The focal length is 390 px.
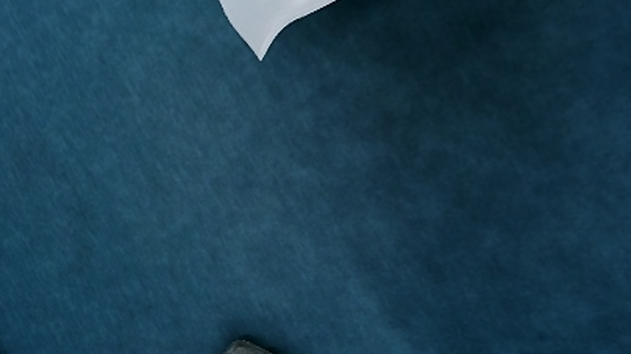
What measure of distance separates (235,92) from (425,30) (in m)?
0.112

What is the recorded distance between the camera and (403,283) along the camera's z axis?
9.11 inches

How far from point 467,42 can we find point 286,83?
97mm

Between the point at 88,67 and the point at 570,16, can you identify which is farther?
the point at 88,67

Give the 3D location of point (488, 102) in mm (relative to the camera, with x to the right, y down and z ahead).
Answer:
(86, -38, 193)

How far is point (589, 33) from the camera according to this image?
17.4 cm

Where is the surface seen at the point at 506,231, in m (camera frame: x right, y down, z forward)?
(0.101, 0.029, 0.207)

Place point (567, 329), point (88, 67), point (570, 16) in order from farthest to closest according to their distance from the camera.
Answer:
point (88, 67) → point (567, 329) → point (570, 16)

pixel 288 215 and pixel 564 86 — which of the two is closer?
pixel 564 86

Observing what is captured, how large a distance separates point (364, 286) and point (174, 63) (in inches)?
7.07

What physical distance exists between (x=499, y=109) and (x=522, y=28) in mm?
39

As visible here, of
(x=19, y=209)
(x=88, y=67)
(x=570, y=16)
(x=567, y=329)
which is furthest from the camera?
(x=19, y=209)

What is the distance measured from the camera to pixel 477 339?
227mm

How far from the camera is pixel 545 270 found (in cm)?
20.6

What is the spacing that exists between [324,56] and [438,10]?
6.2 cm

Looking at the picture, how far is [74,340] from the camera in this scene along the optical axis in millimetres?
331

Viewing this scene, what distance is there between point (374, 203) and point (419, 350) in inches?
3.77

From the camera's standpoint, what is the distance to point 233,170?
24.6 centimetres

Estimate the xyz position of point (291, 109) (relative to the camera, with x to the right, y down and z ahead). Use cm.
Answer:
(-1.4, -3.9, 22.5)

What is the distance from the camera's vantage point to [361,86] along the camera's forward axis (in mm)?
210

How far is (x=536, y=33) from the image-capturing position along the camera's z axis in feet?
0.590

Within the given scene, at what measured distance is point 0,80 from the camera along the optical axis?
11.16 inches

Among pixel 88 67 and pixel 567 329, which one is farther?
pixel 88 67
